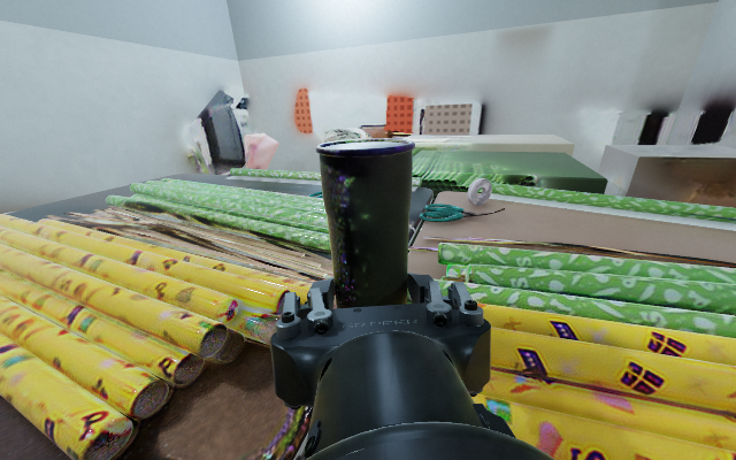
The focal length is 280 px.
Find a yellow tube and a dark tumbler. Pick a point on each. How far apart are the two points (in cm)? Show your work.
Yellow tube: pixel (692, 381), depth: about 17.9 cm
Dark tumbler: pixel (360, 202), depth: about 16.0 cm
Offset across the image: about 23.9 cm
Depth offset = 17.9 - 16.0 = 1.9 cm
Distance = sqrt(offset across the image^2 + depth offset^2) = sqrt(23.9^2 + 1.9^2) = 24.0 cm
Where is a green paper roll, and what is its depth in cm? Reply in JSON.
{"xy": [600, 202], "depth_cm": 59.2}
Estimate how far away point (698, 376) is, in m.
0.179
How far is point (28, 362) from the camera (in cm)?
23.7
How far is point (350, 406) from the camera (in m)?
0.063
